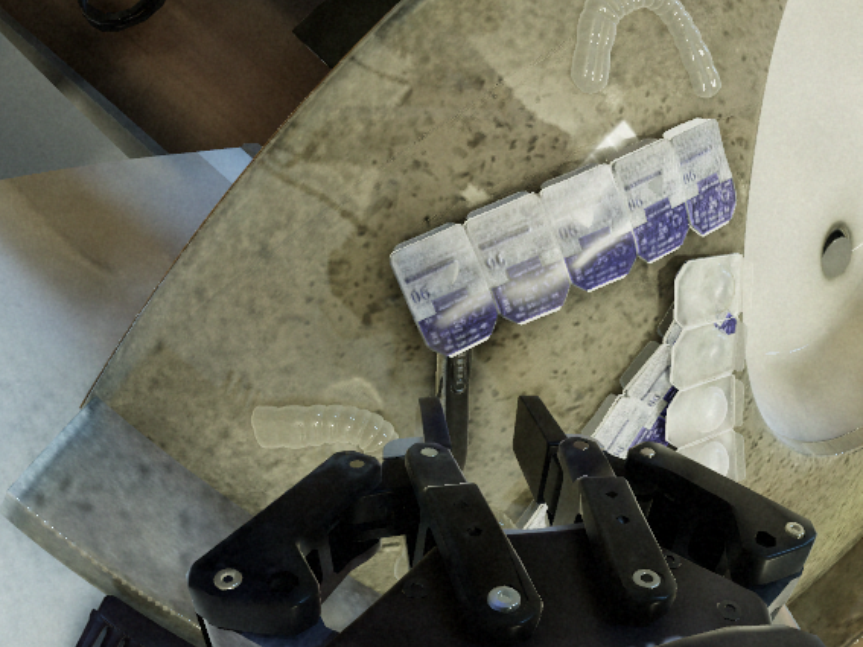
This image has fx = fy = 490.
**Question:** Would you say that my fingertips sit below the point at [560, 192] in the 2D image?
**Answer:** Yes.

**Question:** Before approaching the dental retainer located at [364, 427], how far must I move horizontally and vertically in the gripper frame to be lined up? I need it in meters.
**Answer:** 0.041 m left, then 0.015 m down.

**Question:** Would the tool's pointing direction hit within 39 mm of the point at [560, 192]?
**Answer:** No.

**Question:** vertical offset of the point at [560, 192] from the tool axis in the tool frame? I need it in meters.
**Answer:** 0.080 m up.

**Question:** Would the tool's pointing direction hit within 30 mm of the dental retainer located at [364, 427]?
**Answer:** No.

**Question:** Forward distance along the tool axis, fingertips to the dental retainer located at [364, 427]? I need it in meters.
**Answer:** Approx. 0.026 m.

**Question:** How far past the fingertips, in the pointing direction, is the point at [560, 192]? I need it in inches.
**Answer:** Approx. 0.5 in.

